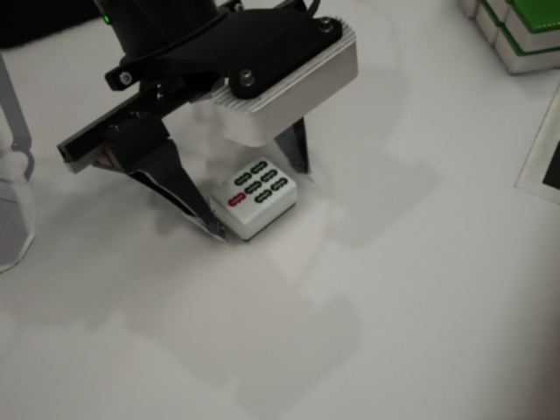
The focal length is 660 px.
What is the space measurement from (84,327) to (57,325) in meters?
0.016

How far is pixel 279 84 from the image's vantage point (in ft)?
0.924

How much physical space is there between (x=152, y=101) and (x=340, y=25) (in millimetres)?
114

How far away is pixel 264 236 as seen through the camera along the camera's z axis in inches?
15.90

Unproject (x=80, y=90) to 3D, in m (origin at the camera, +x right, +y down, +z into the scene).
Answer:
(-0.145, -0.087, 0.480)

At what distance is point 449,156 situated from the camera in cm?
44.0

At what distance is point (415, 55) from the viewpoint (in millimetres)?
499

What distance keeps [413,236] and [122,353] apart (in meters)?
0.184

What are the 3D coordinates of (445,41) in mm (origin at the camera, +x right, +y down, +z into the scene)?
(128, -130, 508)

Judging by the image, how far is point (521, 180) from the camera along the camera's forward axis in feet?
1.402

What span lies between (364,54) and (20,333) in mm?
309

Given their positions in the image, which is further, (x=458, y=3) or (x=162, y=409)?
(x=458, y=3)

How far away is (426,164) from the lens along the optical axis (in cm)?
43.7

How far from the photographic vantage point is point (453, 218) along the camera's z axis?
0.411 m

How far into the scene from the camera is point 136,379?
351 millimetres

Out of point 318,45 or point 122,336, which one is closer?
point 318,45
